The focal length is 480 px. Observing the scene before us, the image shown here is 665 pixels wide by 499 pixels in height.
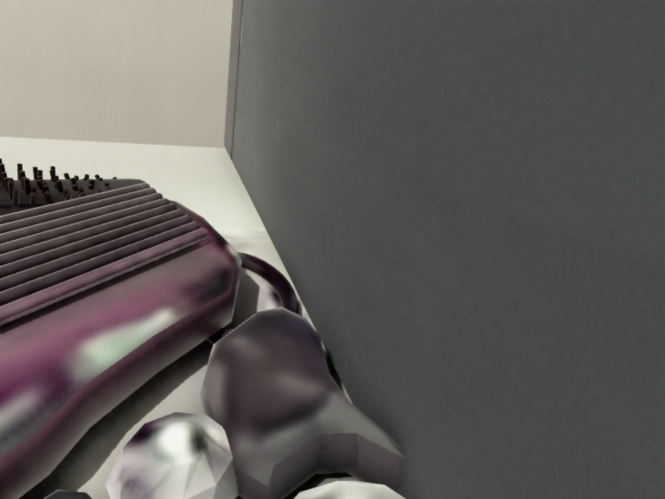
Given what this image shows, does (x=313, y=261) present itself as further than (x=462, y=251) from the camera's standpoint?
Yes

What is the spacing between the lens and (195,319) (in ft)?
0.451

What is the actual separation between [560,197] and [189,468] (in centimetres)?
8.4

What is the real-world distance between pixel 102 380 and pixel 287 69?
129 millimetres

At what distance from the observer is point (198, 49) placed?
54.1cm

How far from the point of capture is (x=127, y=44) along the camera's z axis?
516 millimetres

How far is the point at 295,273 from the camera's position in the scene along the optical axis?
18.0cm

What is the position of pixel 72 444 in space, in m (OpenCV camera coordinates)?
(-0.057, 0.043, 0.106)

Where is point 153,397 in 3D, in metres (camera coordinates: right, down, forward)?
(-0.048, 0.040, 0.129)

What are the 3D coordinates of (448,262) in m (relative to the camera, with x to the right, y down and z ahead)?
(0.022, 0.002, 0.090)

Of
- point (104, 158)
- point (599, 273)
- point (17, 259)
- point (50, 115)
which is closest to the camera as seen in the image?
point (599, 273)

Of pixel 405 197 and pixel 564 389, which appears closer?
pixel 564 389

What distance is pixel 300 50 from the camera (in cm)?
17.1

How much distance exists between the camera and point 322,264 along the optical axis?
15.3 cm

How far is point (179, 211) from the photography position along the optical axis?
17.9 centimetres

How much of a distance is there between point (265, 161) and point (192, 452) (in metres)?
0.146

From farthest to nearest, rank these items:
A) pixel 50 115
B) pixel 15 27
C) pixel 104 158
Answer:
pixel 50 115 > pixel 15 27 > pixel 104 158

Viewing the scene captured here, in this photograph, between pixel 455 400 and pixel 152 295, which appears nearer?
pixel 455 400

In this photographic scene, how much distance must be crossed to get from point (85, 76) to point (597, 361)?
0.581 meters

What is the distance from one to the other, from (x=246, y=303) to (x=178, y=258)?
3.0 cm

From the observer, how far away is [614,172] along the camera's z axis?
2.31 inches

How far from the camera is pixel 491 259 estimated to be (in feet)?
0.260

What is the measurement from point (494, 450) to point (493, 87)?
0.059m
